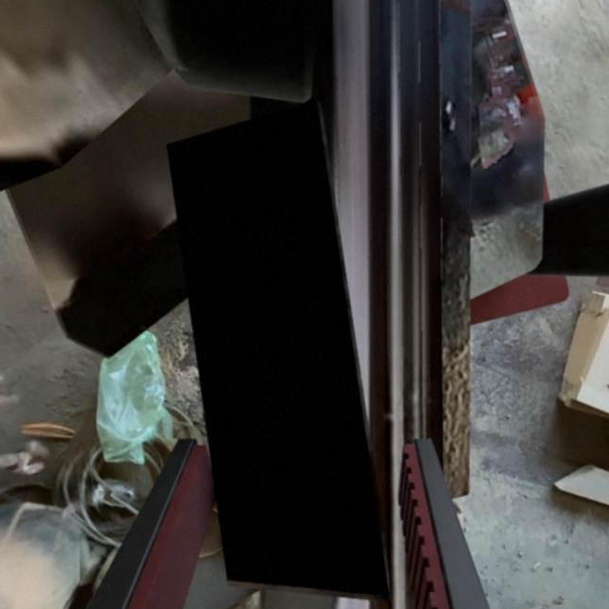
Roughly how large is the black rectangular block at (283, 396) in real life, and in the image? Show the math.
True size ≈ 12.2 cm
Opposite edges: (245, 120), (310, 593)
Apparent size = sqrt((310 - 245)^2 + (593 - 120)^2) = 477 px
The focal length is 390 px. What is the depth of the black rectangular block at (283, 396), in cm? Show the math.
Depth = focal length * true size / apparent size = 390 * 12.2 / 477 = 10.0 cm
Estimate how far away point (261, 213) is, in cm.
9.9
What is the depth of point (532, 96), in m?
0.193
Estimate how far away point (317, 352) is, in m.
0.096
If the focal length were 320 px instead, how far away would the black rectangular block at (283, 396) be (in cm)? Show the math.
Depth = focal length * true size / apparent size = 320 * 12.2 / 477 = 8.2 cm
